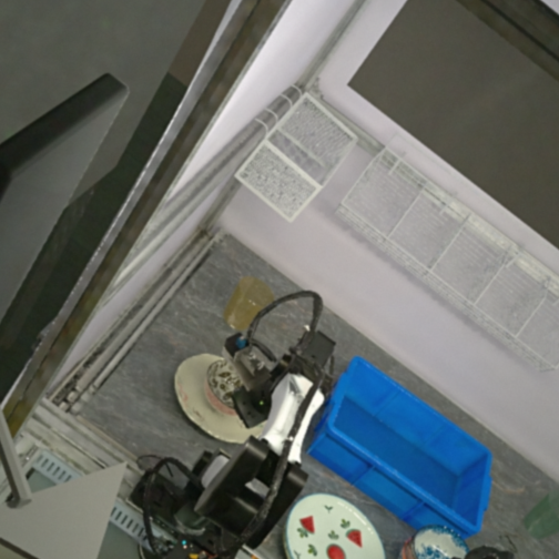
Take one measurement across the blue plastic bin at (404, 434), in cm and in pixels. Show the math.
True size ≈ 37.5 cm
Edges: (327, 401), (483, 512)
Size in pixels = sqrt((483 - 327)^2 + (512 - 401)^2) = 191 px
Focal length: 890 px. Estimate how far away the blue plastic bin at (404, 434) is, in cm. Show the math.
Distance from the camera = focal length * true size / size in pixels = 890 * 37.5 / 191 = 174.7 cm
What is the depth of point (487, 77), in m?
0.68
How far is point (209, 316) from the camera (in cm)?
181.6
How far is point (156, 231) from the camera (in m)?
1.26
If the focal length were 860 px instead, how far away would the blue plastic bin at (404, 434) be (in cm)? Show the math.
Distance from the camera = focal length * true size / size in pixels = 860 * 37.5 / 191 = 168.8 cm
